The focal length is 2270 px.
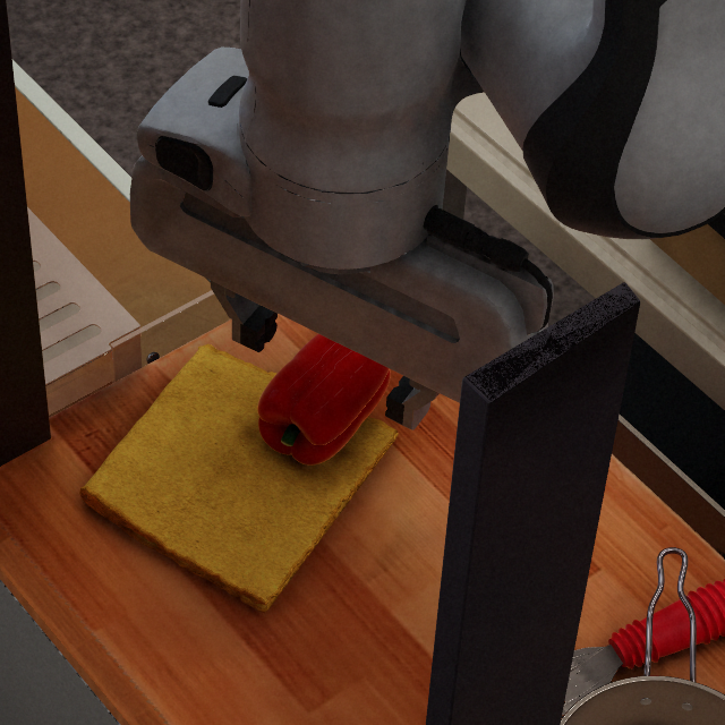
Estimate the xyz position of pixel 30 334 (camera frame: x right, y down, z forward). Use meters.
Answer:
(-0.151, -0.013, 1.034)

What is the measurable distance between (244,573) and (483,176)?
349mm

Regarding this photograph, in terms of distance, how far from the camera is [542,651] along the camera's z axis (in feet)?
2.391

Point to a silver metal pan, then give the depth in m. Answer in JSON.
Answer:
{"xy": [598, 706], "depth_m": 0.979}

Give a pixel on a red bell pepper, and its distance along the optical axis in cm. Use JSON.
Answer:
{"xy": [288, 424], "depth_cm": 106.6}

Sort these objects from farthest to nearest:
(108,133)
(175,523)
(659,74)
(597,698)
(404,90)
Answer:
(108,133)
(175,523)
(597,698)
(404,90)
(659,74)

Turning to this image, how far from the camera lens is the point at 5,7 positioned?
89.4cm

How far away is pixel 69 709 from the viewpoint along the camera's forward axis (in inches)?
41.69

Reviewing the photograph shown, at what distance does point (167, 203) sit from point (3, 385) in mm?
116

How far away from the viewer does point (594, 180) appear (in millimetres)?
847

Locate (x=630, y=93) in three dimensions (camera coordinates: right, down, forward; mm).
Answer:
(97, -97, 824)

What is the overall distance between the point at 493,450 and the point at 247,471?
0.468 metres

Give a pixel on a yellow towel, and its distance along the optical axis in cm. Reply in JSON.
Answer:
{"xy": [255, 510], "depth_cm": 105.8}

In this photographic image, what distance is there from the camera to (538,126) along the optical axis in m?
0.857

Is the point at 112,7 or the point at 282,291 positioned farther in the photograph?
the point at 112,7

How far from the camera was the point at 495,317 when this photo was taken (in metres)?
0.950

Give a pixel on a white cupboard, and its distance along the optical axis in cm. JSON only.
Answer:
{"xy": [35, 90], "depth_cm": 136.8}

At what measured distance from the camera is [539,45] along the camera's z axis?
859 millimetres

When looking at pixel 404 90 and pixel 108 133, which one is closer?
pixel 404 90

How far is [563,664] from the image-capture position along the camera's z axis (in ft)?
2.457

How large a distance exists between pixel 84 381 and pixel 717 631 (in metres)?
0.326
